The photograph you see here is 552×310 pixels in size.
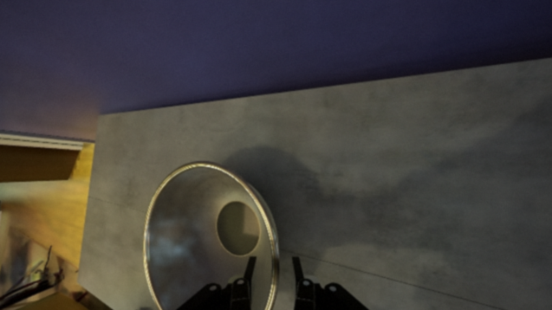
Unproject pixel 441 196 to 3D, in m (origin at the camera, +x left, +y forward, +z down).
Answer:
(-0.166, 0.165, 0.041)

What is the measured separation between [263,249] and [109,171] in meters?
0.45

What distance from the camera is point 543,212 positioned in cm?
13.8

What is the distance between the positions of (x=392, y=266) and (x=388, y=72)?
9.22 inches

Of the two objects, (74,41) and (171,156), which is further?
(171,156)

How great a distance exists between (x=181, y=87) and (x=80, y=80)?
6.07 inches

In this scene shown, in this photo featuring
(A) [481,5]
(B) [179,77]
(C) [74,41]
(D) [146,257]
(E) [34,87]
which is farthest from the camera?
(E) [34,87]

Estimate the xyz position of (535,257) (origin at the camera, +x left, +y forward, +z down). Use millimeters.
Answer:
(-219, 138, 87)

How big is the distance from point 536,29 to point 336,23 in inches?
7.09

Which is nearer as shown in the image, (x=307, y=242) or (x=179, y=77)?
(x=307, y=242)

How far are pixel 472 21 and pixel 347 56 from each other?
99 mm

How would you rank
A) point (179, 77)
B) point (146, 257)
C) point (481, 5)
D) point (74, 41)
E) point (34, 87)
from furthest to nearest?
point (34, 87), point (179, 77), point (146, 257), point (74, 41), point (481, 5)

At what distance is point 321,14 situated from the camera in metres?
0.14

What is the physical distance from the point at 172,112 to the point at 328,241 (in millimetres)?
365

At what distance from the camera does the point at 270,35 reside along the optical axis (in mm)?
163

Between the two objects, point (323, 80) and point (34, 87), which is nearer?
point (323, 80)

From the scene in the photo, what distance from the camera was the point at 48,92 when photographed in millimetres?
314

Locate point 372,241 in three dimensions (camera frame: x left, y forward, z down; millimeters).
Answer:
(-108, 184, 97)

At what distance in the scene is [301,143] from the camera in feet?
0.74

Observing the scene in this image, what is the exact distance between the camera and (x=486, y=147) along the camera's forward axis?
155 millimetres

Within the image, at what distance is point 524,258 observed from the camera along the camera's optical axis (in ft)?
0.46

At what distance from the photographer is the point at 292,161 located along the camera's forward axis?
22.9cm

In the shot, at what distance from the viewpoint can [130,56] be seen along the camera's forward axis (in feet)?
0.66
